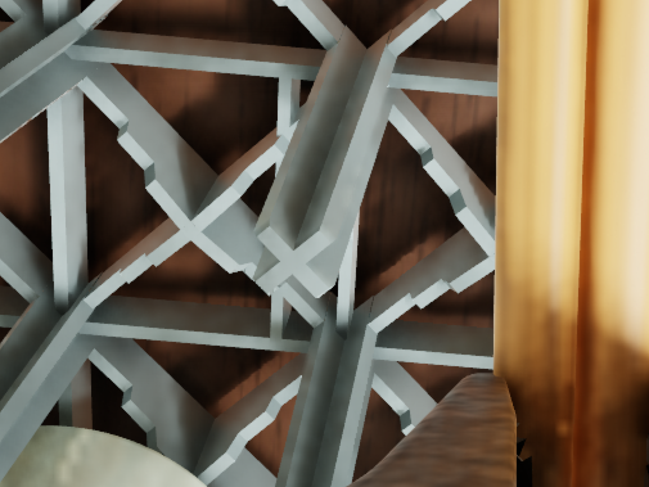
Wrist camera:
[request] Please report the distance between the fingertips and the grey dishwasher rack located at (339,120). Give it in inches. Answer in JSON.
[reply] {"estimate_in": 3.6}
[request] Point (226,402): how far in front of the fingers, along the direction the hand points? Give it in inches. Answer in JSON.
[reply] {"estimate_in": 5.4}
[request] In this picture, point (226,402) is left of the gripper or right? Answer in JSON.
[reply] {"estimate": "left"}
